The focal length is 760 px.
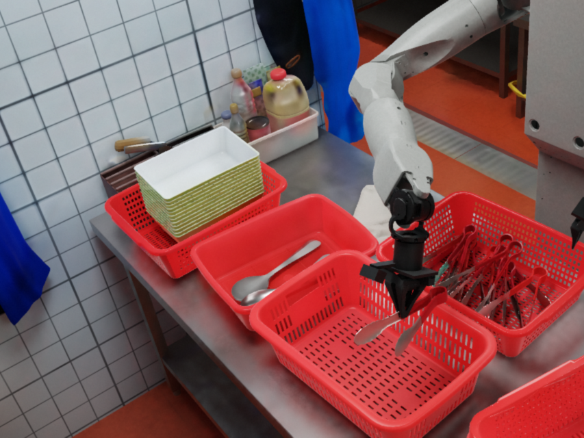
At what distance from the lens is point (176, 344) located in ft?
8.682

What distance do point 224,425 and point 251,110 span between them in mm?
982

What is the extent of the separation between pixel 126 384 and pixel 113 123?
99.2 centimetres

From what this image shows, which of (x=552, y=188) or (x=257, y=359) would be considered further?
(x=552, y=188)

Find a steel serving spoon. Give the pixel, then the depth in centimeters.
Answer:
[243,287], 192.1 centimeters

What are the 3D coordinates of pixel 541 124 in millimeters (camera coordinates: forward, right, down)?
(1727, 572, -216)

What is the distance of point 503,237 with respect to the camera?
71.99 inches

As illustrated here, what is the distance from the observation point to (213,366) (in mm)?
2539

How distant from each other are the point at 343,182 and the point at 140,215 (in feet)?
1.971

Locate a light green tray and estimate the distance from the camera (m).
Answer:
(179, 221), 2.005 m

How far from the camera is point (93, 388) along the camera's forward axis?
262.3 centimetres

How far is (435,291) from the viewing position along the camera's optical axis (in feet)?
5.018

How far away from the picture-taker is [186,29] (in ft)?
7.321

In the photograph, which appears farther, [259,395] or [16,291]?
[16,291]

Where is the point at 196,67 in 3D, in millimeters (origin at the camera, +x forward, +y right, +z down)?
(2306, -289, -461)

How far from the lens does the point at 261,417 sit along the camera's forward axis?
2.342 m

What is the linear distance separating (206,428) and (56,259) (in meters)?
0.789

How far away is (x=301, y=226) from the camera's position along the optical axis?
2052 millimetres

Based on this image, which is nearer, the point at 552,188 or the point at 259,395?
the point at 259,395
